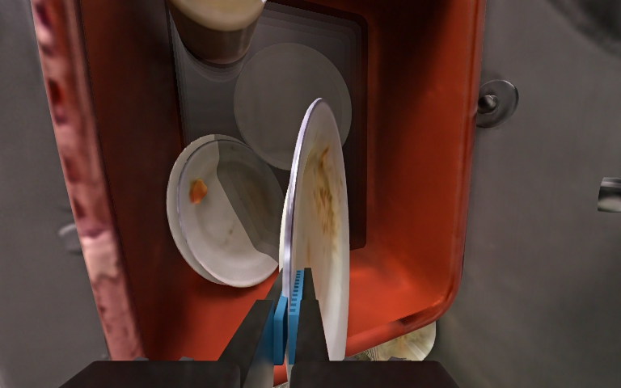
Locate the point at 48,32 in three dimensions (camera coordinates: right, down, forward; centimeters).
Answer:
(-17.4, -10.7, 15.0)

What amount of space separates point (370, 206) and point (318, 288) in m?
0.307

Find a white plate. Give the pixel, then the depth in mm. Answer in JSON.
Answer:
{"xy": [177, 239], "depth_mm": 281}

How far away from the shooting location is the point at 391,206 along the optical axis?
1.449 ft

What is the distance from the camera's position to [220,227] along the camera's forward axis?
0.356 meters

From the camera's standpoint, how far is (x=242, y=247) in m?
0.387

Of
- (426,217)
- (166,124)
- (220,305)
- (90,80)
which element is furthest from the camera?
(426,217)

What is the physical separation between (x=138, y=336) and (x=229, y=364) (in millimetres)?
231

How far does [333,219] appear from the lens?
291mm

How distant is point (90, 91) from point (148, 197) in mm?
109

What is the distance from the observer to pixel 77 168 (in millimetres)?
165

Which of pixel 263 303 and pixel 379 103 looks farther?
pixel 379 103

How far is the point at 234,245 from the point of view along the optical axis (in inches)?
14.68

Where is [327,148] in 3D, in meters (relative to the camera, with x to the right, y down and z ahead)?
(0.018, -0.046, 0.228)

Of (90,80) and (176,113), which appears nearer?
(90,80)

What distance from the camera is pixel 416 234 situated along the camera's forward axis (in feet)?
1.313

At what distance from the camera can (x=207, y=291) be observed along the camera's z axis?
363mm

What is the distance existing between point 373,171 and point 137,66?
1.318 feet
